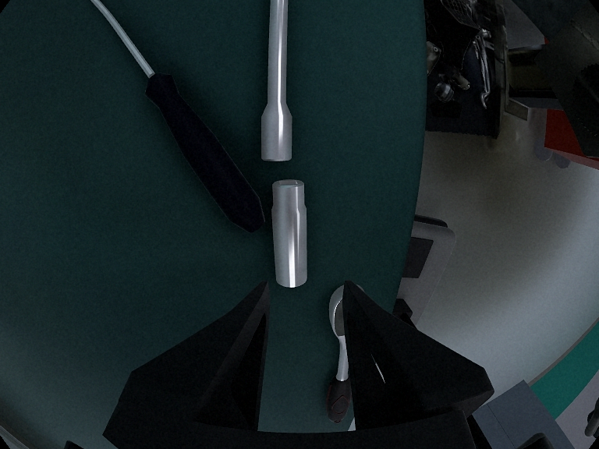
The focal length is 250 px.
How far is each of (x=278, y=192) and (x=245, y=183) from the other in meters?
0.019

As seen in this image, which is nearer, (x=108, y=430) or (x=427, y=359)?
(x=108, y=430)

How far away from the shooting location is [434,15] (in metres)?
0.532

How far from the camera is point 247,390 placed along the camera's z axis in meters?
0.080

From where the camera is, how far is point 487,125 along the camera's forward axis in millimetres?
744

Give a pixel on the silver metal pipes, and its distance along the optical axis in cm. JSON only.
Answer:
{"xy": [483, 93], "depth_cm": 64.6}

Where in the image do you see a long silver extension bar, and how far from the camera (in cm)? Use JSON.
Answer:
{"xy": [275, 118], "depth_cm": 12.1}

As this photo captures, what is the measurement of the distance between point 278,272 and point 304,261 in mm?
18

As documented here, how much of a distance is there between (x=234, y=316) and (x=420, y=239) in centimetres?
79.8

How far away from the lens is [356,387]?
0.265 ft

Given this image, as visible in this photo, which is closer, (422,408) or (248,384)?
(422,408)

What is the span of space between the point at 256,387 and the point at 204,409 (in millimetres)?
51

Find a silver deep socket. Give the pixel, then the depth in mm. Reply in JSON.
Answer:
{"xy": [287, 261], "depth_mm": 148}

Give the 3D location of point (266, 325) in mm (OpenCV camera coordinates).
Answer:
(-14, 43, 101)

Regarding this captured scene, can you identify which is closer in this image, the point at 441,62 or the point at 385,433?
the point at 385,433

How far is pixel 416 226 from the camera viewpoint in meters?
0.763

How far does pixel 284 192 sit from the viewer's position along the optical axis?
5.29 inches

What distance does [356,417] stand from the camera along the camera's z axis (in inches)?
3.02

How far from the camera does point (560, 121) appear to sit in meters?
0.639

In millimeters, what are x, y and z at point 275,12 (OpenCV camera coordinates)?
(-13, -116, 103)
